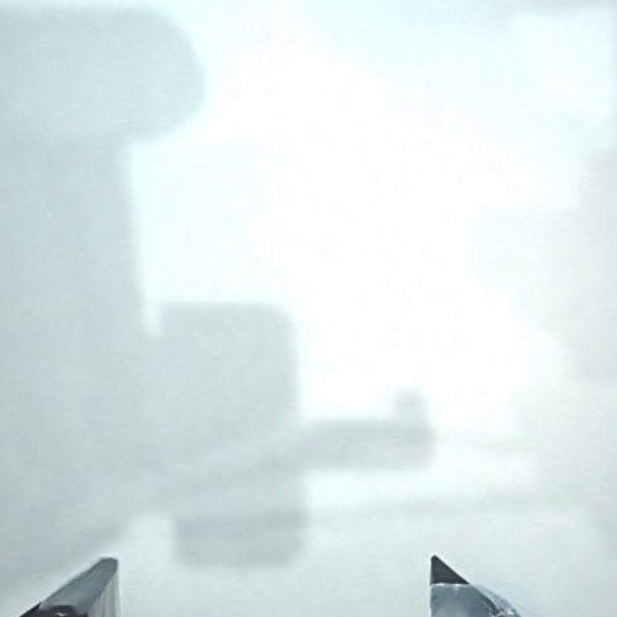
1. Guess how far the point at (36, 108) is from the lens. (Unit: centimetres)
18.4 cm
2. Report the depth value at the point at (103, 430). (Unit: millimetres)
189 mm
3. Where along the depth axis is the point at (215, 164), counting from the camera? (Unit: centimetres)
18.4 cm
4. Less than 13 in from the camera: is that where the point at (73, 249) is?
yep
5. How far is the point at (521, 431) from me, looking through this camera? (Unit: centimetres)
18.7 cm
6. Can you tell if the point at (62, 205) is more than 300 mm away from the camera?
nope
